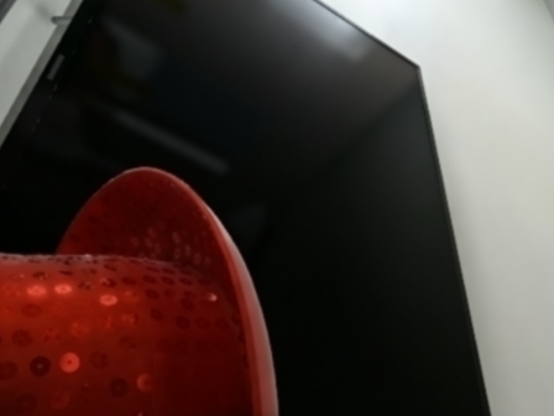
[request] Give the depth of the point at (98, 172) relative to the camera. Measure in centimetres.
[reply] 47.5 cm
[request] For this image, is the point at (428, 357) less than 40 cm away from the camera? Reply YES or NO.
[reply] NO
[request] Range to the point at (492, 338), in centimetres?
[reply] 107.5 cm
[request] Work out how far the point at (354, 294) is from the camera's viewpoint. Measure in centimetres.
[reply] 58.8 cm
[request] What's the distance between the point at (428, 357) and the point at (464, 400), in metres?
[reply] 0.060 m
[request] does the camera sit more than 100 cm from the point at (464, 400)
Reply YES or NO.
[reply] NO
